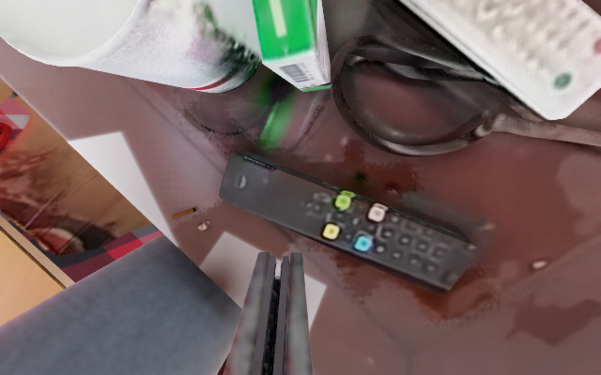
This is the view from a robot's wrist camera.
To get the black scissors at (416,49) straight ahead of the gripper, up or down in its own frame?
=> up
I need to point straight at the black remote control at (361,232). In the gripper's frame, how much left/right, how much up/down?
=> 1.9 in right, then 1.3 in down
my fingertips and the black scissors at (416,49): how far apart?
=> 5.5 in
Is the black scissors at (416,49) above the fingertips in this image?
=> yes
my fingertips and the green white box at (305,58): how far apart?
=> 3.2 in
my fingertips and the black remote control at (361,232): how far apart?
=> 3.5 in
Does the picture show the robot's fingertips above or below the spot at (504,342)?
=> above
